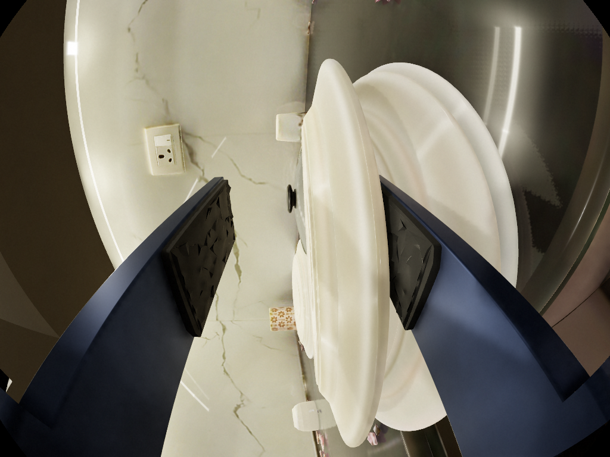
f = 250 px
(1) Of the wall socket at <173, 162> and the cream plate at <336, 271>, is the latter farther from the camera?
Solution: nope
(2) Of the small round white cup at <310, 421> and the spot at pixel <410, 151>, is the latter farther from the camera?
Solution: nope
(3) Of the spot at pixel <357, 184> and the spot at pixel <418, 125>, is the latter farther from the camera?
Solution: yep
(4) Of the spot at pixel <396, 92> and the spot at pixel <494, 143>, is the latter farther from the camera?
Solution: nope
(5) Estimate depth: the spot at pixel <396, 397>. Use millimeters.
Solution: I'd estimate 123 mm.
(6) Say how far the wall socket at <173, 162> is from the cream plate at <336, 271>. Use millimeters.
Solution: They're about 567 mm apart.
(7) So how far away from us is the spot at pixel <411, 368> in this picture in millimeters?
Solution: Its depth is about 106 mm.
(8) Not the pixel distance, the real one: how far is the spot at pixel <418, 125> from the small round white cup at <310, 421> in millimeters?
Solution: It comes to 629 mm.
